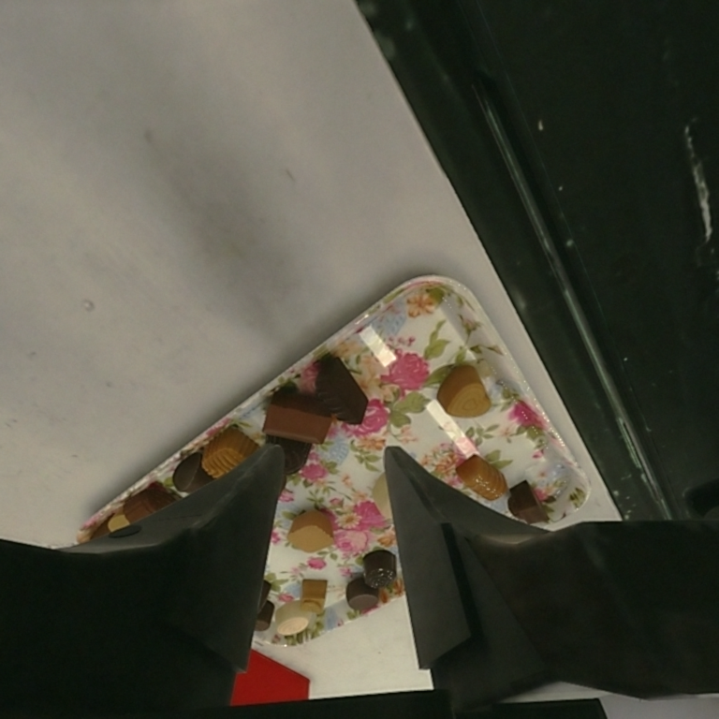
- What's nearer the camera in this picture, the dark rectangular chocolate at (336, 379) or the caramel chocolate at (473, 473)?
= dark rectangular chocolate
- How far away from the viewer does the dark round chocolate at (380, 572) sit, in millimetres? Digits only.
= 263
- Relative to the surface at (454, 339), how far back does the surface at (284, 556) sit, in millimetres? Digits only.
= 81
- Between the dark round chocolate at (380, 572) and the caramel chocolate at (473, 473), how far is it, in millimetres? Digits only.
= 111
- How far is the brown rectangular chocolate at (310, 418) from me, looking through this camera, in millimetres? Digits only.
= 193
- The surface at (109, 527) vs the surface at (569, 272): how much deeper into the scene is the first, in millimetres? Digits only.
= 30
